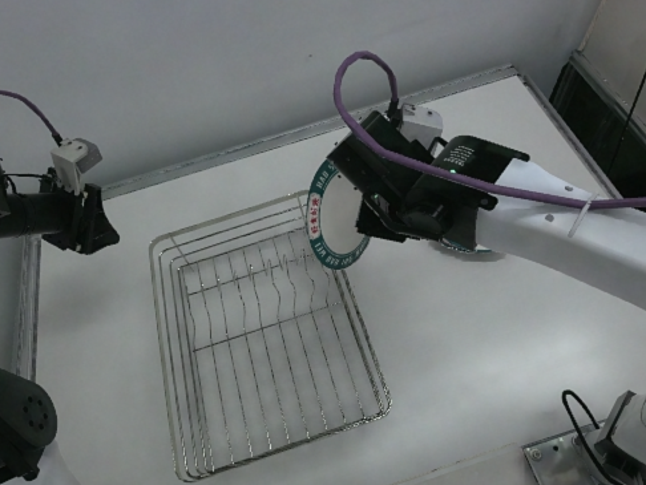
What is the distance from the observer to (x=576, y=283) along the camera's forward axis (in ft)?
2.566

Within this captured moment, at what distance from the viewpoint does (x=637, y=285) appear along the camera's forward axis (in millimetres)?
300

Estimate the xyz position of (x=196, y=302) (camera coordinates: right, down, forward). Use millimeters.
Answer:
(-237, 112, 859)

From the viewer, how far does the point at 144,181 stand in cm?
104.1

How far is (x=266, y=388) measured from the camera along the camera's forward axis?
763mm

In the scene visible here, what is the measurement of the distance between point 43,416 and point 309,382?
41.0 centimetres

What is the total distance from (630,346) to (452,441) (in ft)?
1.063

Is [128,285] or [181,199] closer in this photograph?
[128,285]

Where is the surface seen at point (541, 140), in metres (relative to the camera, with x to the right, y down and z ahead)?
(0.450, -0.211, 0.939)

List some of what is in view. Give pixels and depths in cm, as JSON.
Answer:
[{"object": "silver wire dish rack", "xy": [153, 274], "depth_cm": 77.3}]

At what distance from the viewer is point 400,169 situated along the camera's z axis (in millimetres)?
409

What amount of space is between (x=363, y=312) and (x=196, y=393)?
1.011ft

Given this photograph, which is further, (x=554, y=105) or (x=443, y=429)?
(x=554, y=105)

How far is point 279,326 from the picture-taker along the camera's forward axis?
78.1 centimetres

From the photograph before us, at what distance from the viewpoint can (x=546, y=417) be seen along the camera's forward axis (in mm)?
687

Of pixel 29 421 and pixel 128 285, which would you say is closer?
pixel 29 421

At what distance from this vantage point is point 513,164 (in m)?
0.353

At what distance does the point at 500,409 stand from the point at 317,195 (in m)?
0.441
